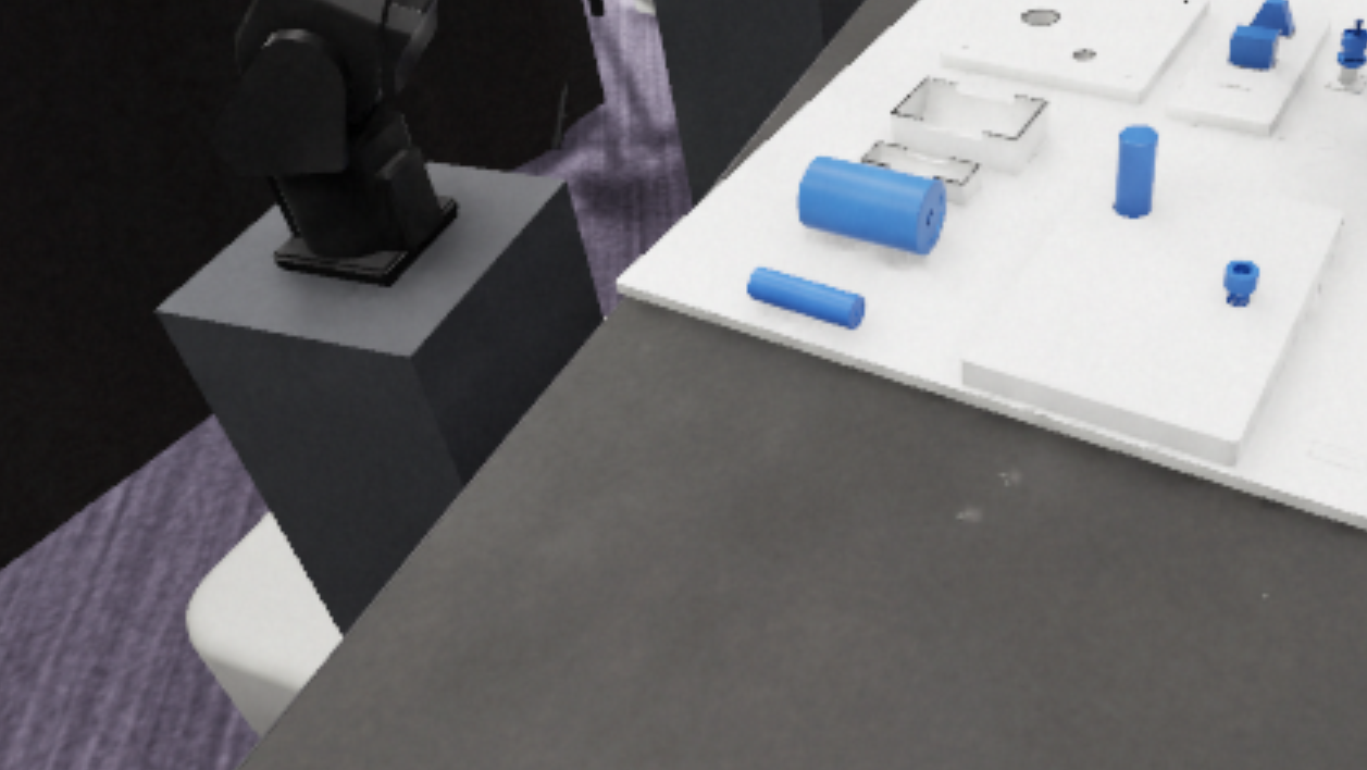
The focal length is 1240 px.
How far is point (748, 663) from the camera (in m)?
0.40
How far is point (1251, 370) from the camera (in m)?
0.45
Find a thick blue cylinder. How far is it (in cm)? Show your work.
Position in the image: (895, 194)
Opposite edges: (799, 186), (945, 221)
Apparent size = sqrt((945 - 799)**2 + (221 - 186)**2) = 150 px
Actual size ~ 6.5 cm
Distance = focal length * actual size / apparent size = 1240 * 6.5 / 150 = 53.7 cm
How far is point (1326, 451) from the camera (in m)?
0.44
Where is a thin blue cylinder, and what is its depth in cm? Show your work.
Position in the image: (846, 314)
Opposite edges: (747, 280), (863, 314)
Apparent size = sqrt((863 - 747)**2 + (314 - 280)**2) = 121 px
Actual size ~ 5.2 cm
Distance = focal length * actual size / apparent size = 1240 * 5.2 / 121 = 53.3 cm
